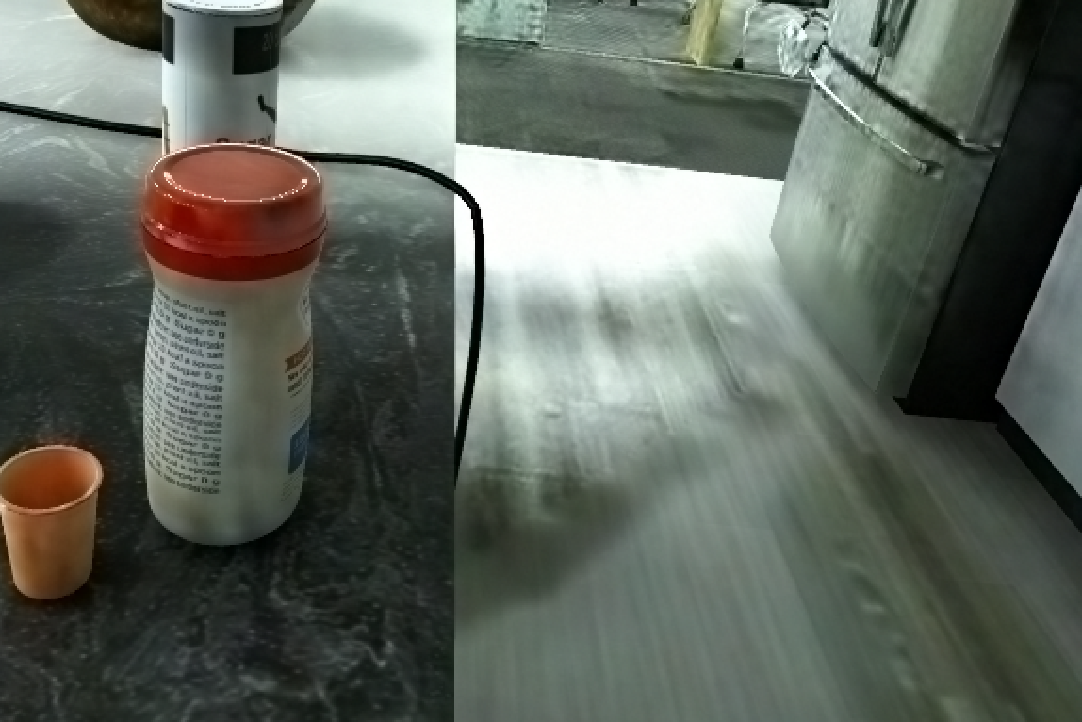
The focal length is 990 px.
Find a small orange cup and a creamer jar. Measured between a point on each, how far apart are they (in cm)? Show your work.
Small orange cup: at (31, 502), depth: about 42.5 cm
Creamer jar: at (232, 479), depth: about 43.0 cm
Offset across the image: about 8.5 cm
Depth offset = 43.0 - 42.5 = 0.5 cm
Total distance = sqrt(offset across the image^2 + depth offset^2) = sqrt(8.5^2 + 0.5^2) = 8.5 cm
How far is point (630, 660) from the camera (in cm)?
166.0
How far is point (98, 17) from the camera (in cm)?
109.1
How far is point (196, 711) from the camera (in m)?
0.376
